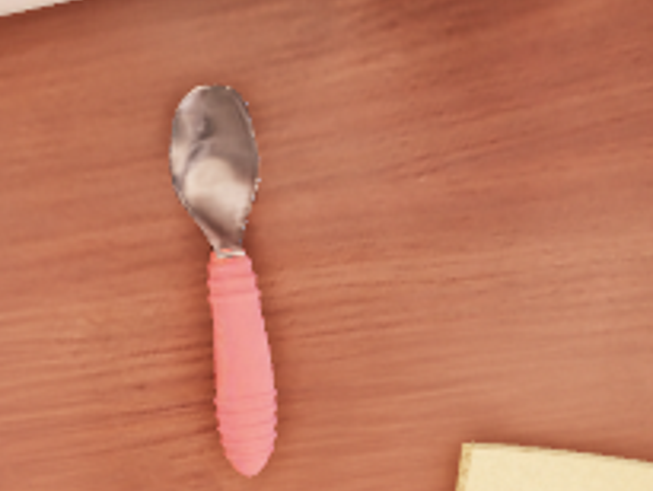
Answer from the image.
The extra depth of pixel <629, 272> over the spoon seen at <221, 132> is 4.1 cm.
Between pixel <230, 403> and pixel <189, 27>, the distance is 13.1 cm.
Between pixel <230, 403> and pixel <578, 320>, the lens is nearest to pixel <230, 403>.
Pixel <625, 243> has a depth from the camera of 22.0 cm.
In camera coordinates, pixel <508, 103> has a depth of 21.2 cm.
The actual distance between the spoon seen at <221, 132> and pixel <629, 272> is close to 15.9 cm.
